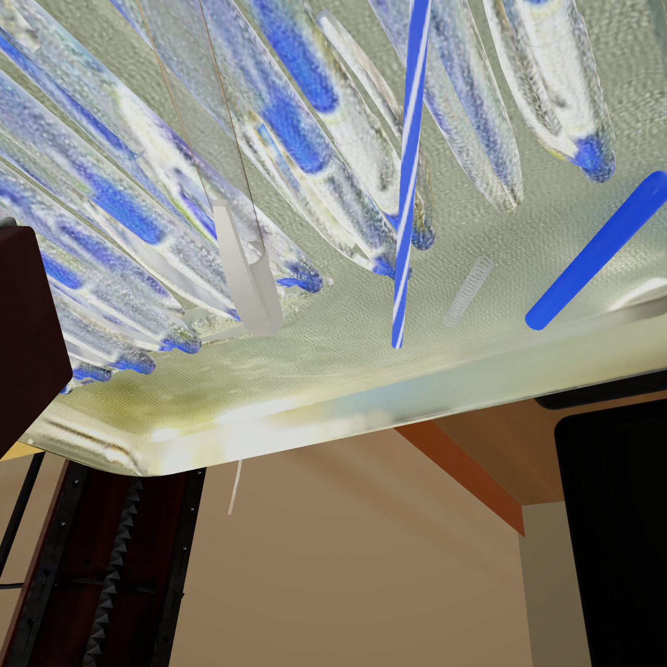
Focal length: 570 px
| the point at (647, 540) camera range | 725 millimetres |
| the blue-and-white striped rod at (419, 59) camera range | 90 millimetres |
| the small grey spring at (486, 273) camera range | 147 millimetres |
